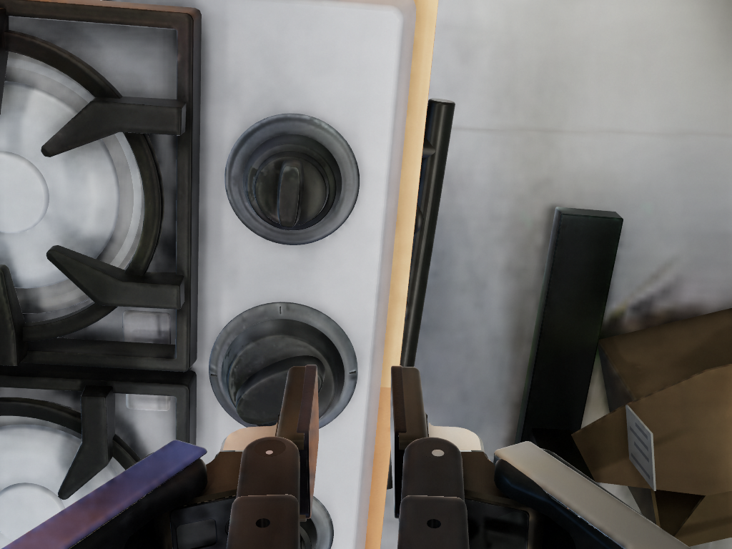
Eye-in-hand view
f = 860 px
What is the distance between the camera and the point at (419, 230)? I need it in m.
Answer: 0.408 m.
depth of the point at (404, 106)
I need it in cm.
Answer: Close to 32.4 cm.
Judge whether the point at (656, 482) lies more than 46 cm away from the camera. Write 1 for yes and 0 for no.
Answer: 1
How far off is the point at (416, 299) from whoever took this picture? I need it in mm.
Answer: Looks like 420 mm.
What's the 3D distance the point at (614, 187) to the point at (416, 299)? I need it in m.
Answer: Estimated: 0.579 m.
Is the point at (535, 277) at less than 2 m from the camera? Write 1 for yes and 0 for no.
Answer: 1
